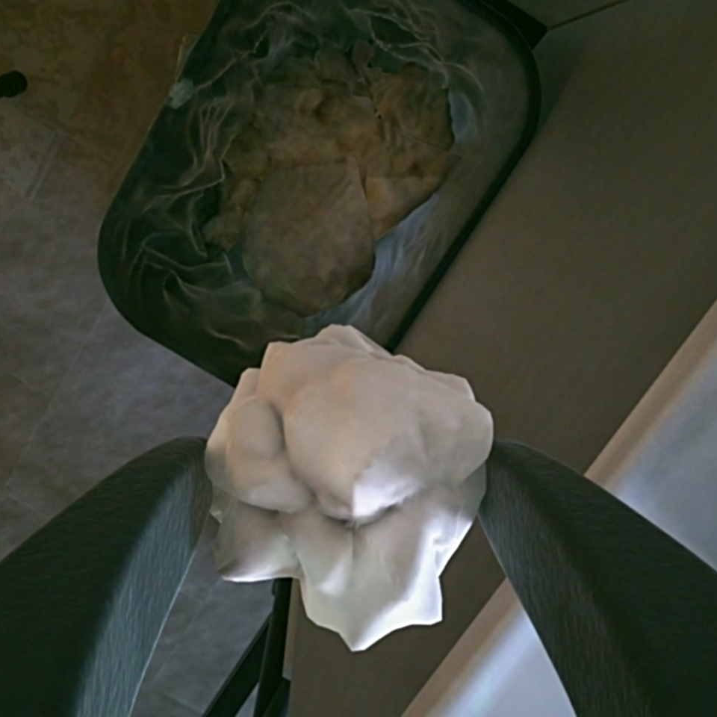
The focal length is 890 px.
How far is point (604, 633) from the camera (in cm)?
11.0
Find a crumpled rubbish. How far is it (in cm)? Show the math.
Position in the image: (323, 224)
Opposite edges: (293, 167), (320, 312)
Span in the image = √((320 - 293)² + (312 - 167)²) = 147 px
Actual span ≈ 15.1 cm
Distance = focal length · actual span / span in the image = 890 · 15.1 / 147 = 91.4 cm
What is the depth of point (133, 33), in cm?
100.2
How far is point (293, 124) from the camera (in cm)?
86.4
